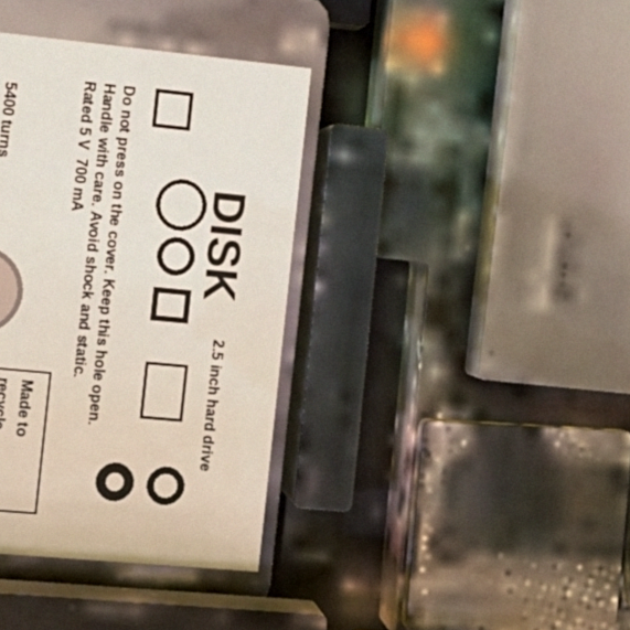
**I want to know how far the spot at (65,86) is from the camera.
A) 22cm
B) 32cm
C) 16cm
D) 45cm**
C)

**How far into the scene is the spot at (219,390), counting from the camera?
A) 16cm
B) 49cm
C) 85cm
D) 28cm**
A)

**From the camera, how far is the spot at (375,358)?
A) 33cm
B) 18cm
C) 60cm**
B)

